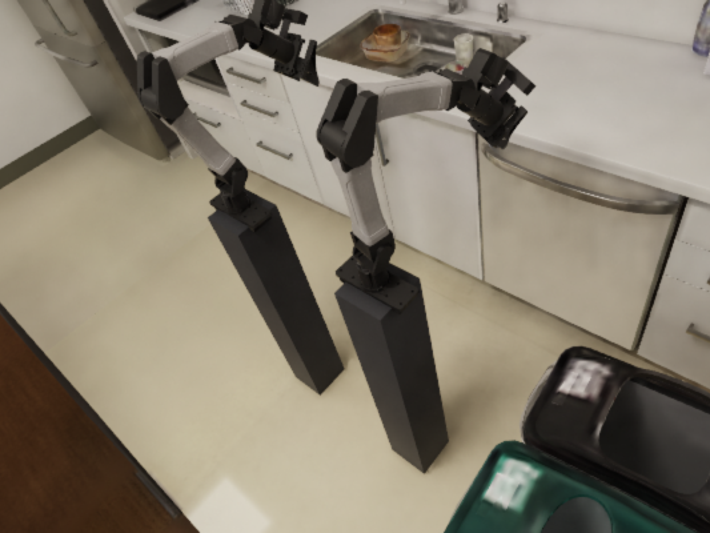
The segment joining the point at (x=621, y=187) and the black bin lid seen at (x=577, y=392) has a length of 1.9 feet.
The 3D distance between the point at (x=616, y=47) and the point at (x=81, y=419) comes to 7.9 feet.
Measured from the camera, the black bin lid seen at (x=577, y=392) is 3.8 feet away.
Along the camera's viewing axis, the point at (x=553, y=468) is 3.5 feet out.
